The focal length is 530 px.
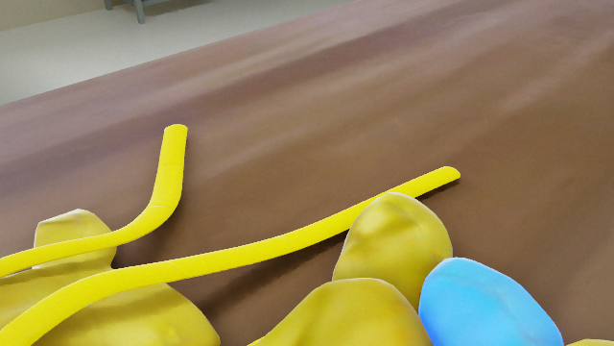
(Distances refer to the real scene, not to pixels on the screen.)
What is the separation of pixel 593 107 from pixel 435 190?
0.119 metres

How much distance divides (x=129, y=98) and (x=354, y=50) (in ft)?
0.479

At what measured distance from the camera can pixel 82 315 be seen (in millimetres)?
127

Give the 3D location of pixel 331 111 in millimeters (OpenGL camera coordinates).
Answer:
(13, 32, -273)

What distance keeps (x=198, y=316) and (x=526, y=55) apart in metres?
0.278

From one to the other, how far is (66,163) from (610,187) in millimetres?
229

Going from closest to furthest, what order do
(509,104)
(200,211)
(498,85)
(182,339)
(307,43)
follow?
1. (182,339)
2. (200,211)
3. (509,104)
4. (498,85)
5. (307,43)

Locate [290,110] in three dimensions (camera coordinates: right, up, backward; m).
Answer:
(-0.009, 0.033, -0.275)

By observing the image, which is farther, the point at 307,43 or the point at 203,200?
the point at 307,43

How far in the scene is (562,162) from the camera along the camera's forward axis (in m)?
0.225

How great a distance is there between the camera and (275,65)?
0.328 m

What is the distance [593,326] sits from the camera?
0.496ft

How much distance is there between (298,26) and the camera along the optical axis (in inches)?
15.51

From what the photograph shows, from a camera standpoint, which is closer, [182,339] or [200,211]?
[182,339]

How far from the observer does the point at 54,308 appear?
0.385 ft

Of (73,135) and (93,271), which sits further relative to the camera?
(73,135)

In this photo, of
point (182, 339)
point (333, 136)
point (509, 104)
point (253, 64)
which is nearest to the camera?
point (182, 339)

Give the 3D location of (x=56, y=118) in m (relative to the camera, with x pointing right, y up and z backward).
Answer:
(-0.130, 0.028, -0.273)

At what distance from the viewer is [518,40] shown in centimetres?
35.5

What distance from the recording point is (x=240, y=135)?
0.252m

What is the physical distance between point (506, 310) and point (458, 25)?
302 mm

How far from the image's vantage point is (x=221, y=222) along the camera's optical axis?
0.196 m

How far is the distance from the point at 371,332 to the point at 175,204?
95 mm
